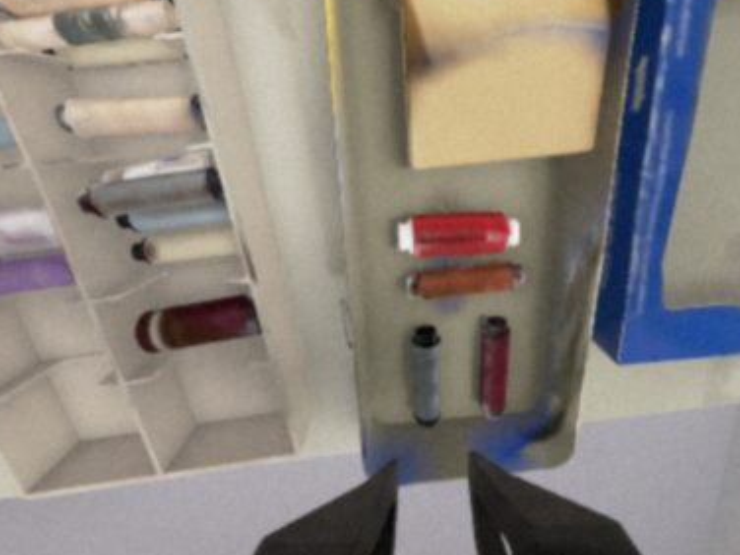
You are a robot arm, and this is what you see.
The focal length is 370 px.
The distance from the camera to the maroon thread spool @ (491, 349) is 19 cm.
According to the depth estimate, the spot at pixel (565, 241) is 17 cm from the camera.
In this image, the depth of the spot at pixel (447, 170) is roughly 17 cm.
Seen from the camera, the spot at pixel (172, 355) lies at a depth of 20 cm.
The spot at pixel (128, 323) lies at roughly 19 cm from the camera.
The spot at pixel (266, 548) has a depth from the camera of 8 cm.
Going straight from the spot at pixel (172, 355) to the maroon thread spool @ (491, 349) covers 16 cm.
